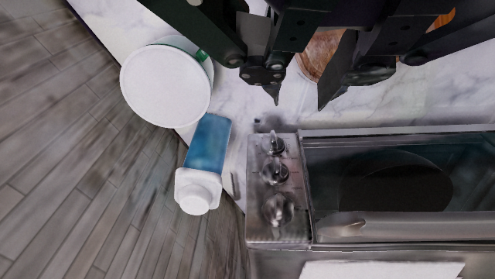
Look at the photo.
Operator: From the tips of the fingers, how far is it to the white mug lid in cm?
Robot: I estimate 18.6 cm.
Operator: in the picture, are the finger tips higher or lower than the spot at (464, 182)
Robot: The finger tips are higher in the picture.
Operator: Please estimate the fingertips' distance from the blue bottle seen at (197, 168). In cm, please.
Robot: About 17.9 cm straight-line.
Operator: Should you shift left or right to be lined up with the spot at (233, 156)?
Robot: Looks like left.
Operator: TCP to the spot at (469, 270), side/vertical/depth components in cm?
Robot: Approximately 22.6 cm right, 17.5 cm down and 14.9 cm forward.
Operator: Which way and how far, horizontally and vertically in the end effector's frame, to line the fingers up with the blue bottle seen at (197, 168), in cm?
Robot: To line the gripper up with the blue bottle seen at (197, 168) in its own frame, it should move 11.1 cm left and 5.2 cm down.
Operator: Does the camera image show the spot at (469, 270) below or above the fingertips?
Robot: In the camera image, the spot at (469, 270) is below the fingertips.
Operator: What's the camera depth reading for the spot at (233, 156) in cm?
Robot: I'd say 47.7 cm.
